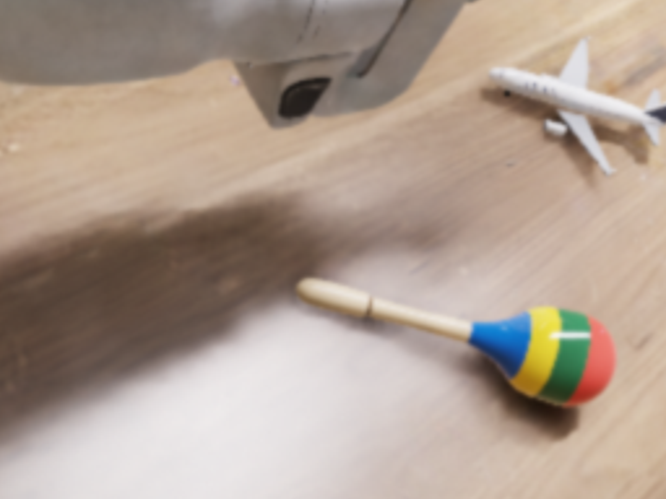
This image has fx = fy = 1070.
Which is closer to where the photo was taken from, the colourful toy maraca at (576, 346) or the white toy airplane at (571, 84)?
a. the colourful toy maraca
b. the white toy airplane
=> a.
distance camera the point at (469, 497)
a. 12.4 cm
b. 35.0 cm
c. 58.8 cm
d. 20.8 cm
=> c.
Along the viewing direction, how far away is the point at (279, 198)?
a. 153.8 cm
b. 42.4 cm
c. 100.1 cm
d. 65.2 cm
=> d.
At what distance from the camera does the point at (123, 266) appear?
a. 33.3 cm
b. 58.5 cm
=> b.
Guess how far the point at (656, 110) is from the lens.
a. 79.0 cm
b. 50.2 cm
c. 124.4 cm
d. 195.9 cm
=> a.
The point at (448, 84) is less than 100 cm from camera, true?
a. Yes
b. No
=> a.
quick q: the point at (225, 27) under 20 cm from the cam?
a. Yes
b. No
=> b.
